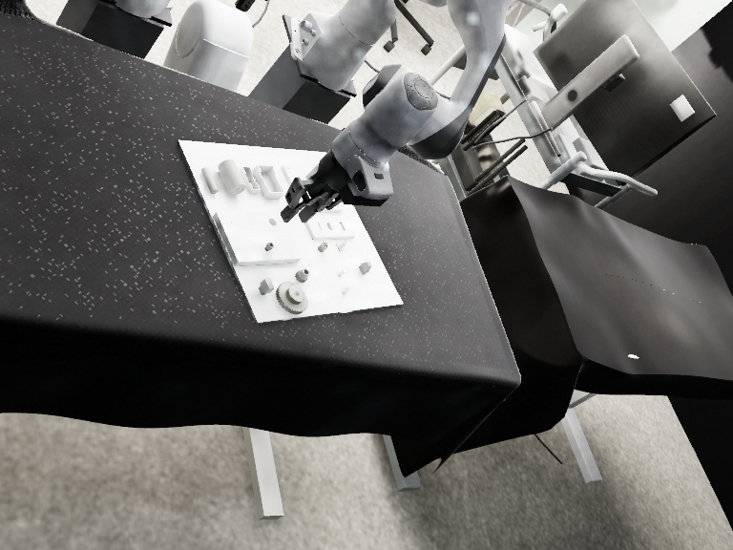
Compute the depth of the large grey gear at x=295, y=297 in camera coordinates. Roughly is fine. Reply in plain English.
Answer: 1.4 m or so.
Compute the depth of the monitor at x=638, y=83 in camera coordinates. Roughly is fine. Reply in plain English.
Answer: 2.4 m or so.
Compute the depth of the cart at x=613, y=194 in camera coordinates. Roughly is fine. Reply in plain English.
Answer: 2.6 m or so.
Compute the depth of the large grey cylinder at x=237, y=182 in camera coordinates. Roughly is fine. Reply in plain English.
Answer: 1.4 m or so.
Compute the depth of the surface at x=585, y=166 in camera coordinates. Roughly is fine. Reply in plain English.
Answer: 2.4 m or so.
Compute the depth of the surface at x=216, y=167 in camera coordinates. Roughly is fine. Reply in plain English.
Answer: 1.5 m or so.
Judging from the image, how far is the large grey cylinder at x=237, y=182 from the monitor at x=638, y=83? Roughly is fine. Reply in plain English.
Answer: Just about 1.5 m.
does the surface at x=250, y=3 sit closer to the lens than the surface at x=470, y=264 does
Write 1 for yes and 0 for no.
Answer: 1
